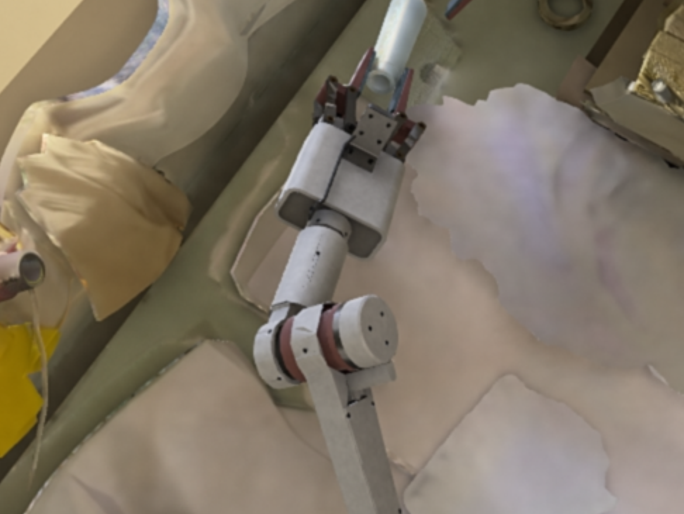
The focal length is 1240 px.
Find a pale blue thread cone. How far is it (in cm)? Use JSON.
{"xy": [400, 20], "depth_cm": 114.3}
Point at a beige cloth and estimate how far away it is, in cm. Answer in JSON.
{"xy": [80, 207], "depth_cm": 103.7}
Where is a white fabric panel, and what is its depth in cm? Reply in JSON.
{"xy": [494, 483], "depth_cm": 108.3}
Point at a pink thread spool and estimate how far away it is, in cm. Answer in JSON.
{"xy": [3, 276], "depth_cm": 96.1}
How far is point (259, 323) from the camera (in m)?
1.16
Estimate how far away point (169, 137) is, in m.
1.09
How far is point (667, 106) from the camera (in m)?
1.02
